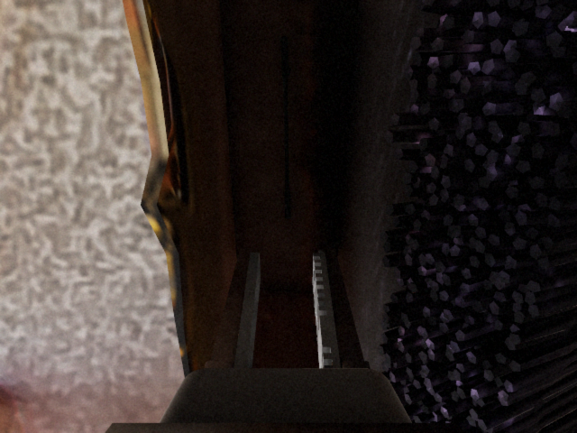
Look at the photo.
From where the camera is, is the point at 22,4 the more distant one compared to the point at 160,62?
yes
Checking: how far is the black rod @ 284,70 from my camera right now (inches)? Leave out the unit.
10.6
The point at 42,14 vs the point at 514,337: is the first one nearer the camera?
no
What distance is the point at 558,214 from the camera at (inches)? Leave out the unit.
4.2
The point at 232,346 and the point at 233,213: how much farther off is the second one (inches)? Leave out the unit.
8.0
What is the Euclidean distance between the black rod @ 284,70 and the point at 42,14 (inches)? Leave out the unit.
5.6
